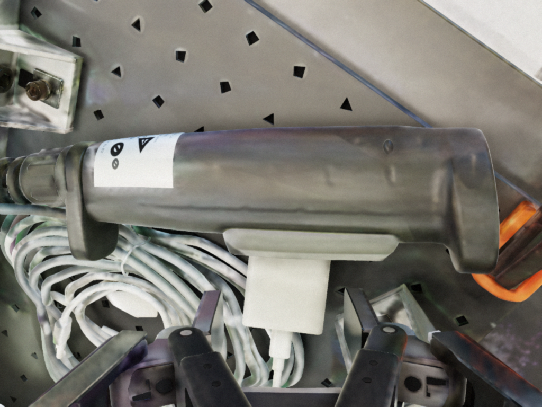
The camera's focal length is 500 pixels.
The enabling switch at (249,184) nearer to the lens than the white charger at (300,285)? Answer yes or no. Yes.
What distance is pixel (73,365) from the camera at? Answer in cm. 31.4 centimeters.
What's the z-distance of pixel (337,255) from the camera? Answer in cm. 19.9 centimeters.
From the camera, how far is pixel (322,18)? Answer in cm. 21.9 centimeters.
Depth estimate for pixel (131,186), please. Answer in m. 0.204 meters.
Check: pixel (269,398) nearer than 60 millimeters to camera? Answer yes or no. No.
